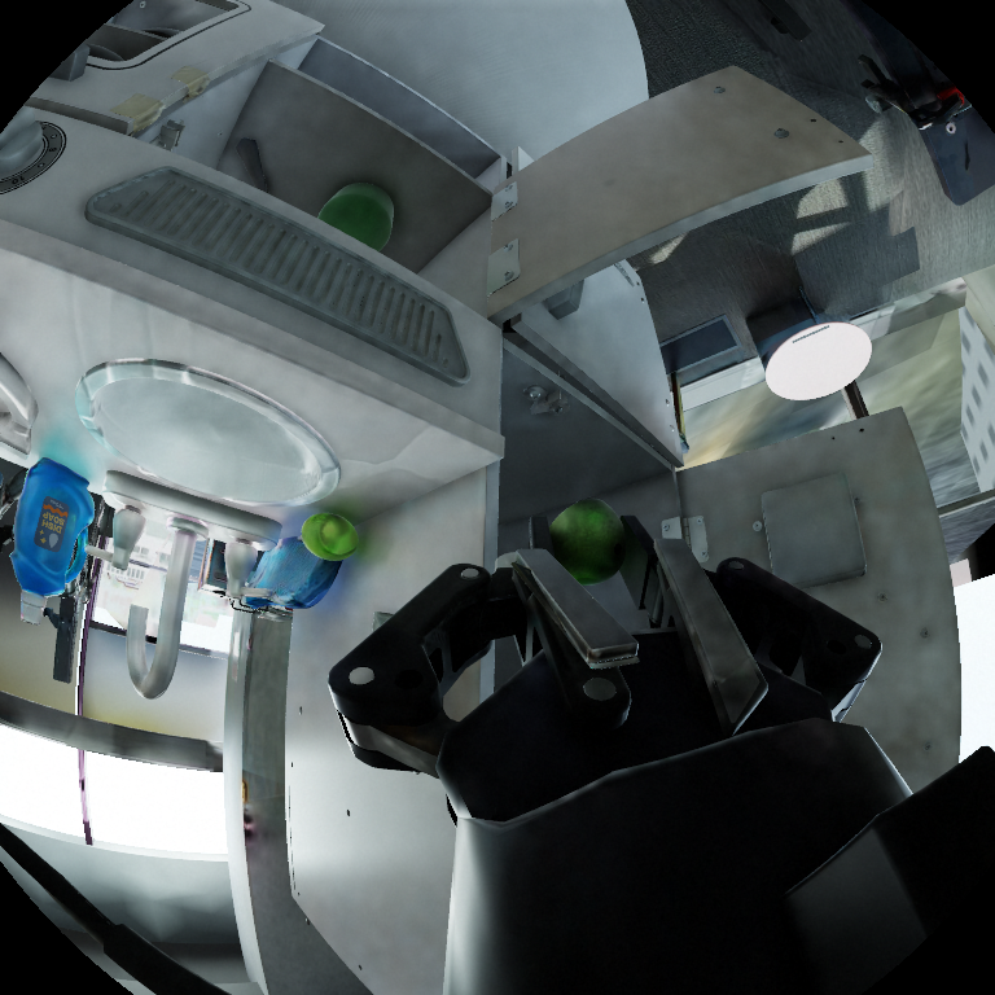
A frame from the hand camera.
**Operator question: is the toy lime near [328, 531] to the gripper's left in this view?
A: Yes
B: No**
A

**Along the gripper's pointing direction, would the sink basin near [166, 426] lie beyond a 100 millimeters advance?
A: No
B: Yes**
A

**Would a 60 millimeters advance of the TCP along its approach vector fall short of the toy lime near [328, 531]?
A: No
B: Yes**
B

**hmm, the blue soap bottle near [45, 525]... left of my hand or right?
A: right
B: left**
B

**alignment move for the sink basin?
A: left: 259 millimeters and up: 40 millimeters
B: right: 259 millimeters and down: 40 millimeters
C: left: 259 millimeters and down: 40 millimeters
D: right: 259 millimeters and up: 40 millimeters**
A

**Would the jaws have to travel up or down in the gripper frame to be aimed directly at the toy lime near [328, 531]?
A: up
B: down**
B

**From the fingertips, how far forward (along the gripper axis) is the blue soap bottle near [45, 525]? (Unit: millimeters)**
7 millimeters

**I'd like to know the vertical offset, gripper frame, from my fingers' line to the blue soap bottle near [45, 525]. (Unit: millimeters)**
Down: 11 millimeters

